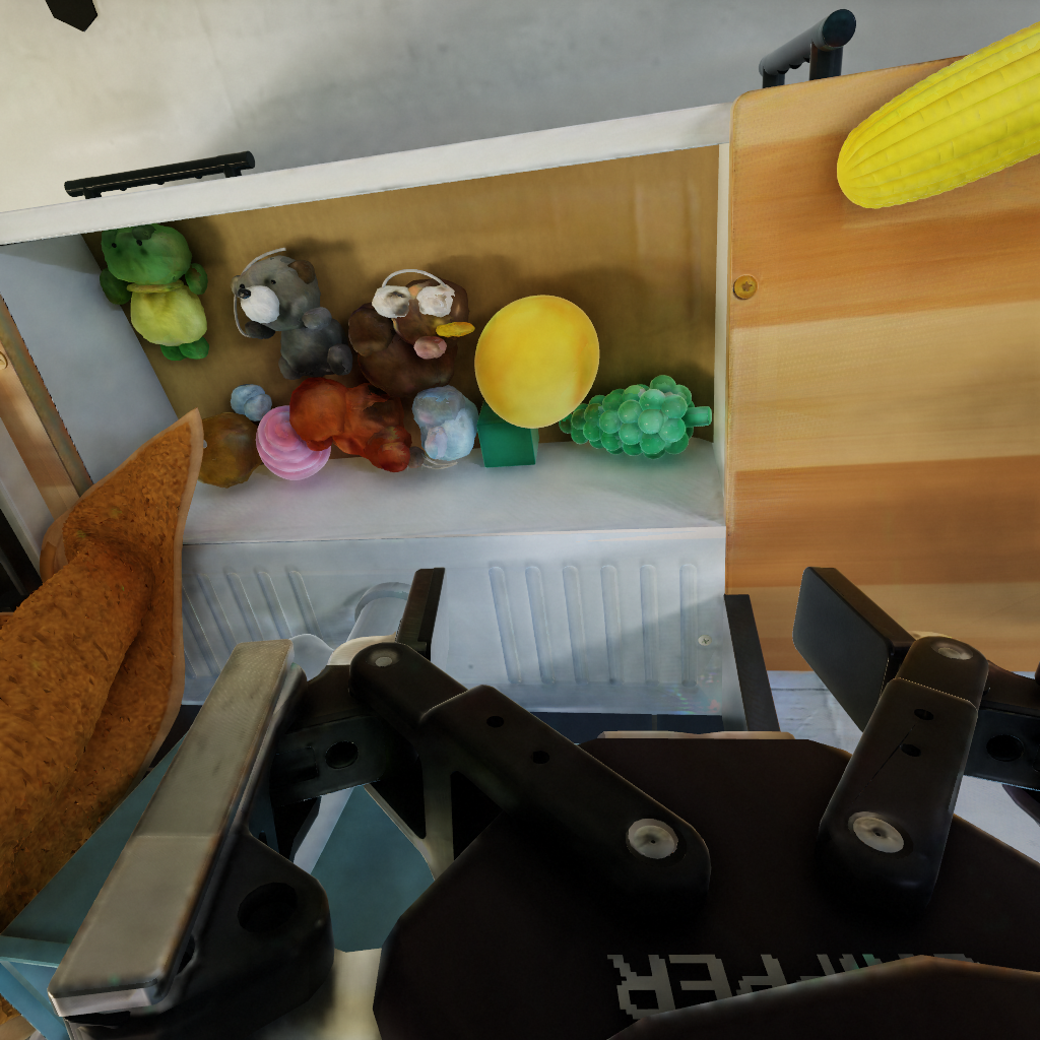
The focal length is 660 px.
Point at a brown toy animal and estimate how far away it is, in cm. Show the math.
Pixel: (409, 354)
Endpoints: (381, 389), (433, 276)
Apparent size = sqrt((433 - 381)^2 + (389 - 276)^2) = 124 px
Physical size ≈ 6.6 cm
Distance from the camera = focal length * physical size / apparent size = 660 * 6.6 / 124 = 35.1 cm
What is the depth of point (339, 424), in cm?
36.3
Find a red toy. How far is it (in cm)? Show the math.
Pixel: (378, 425)
Endpoints: (289, 402), (411, 436)
Apparent size = sqrt((411 - 289)^2 + (436 - 402)^2) = 127 px
Physical size ≈ 6.8 cm
Distance from the camera = focal length * physical size / apparent size = 660 * 6.8 / 127 = 35.3 cm
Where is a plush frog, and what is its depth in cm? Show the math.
Pixel: (138, 261)
Endpoints: (104, 292), (205, 291)
Apparent size = sqrt((205 - 104)^2 + (292 - 291)^2) = 101 px
Physical size ≈ 5.4 cm
Distance from the camera = focal length * physical size / apparent size = 660 * 5.4 / 101 = 35.3 cm
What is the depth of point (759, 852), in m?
0.078
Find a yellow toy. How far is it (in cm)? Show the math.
Pixel: (934, 146)
Endpoints: (927, 77), (976, 180)
Apparent size = sqrt((976 - 927)^2 + (180 - 77)^2) = 114 px
Physical size ≈ 3.3 cm
Distance from the camera = focal length * physical size / apparent size = 660 * 3.3 / 114 = 19.1 cm
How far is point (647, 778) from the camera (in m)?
0.090
